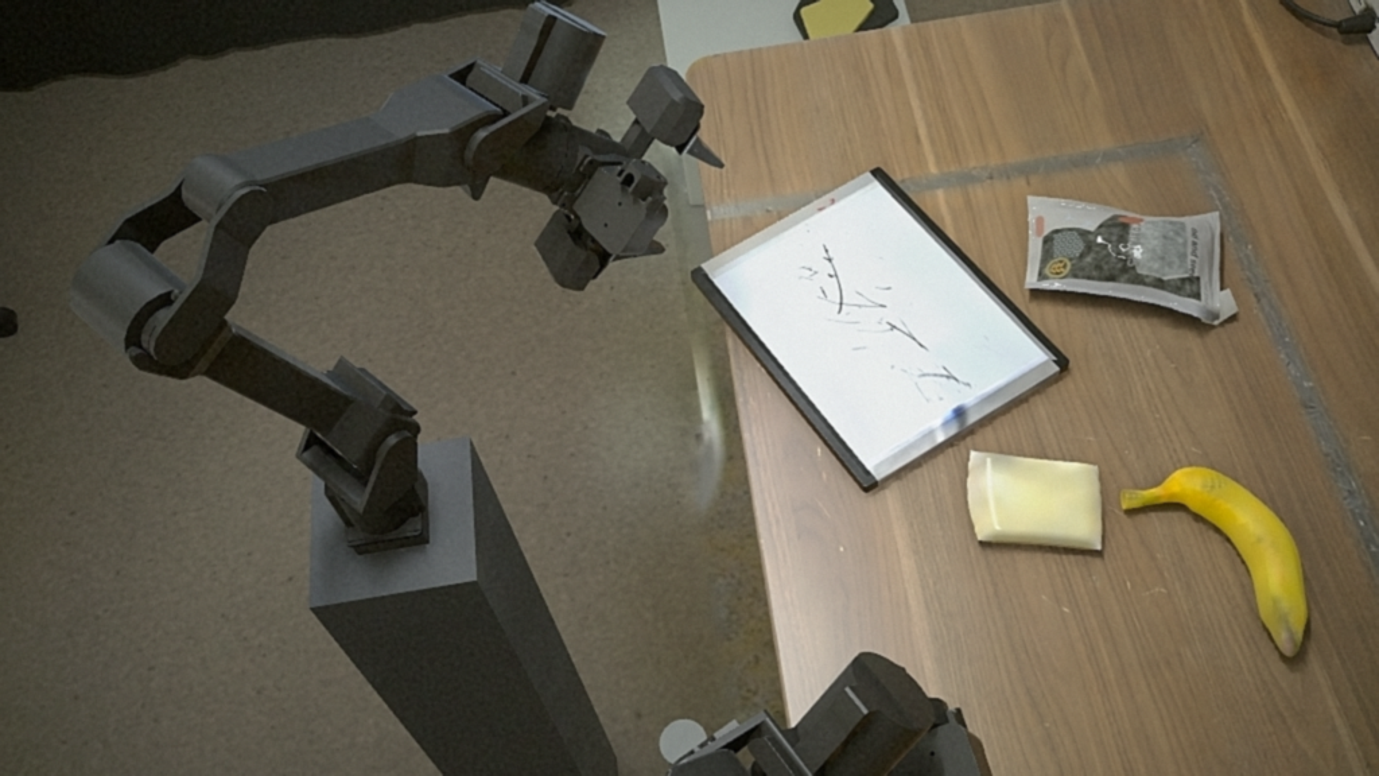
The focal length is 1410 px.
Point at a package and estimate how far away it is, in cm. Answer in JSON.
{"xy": [1060, 260], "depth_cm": 122.8}
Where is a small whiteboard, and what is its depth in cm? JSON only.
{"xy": [946, 352], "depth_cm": 121.0}
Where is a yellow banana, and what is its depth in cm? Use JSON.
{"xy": [1222, 501], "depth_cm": 108.5}
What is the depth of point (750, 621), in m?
2.041
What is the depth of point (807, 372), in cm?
121.4
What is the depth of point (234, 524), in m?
2.223
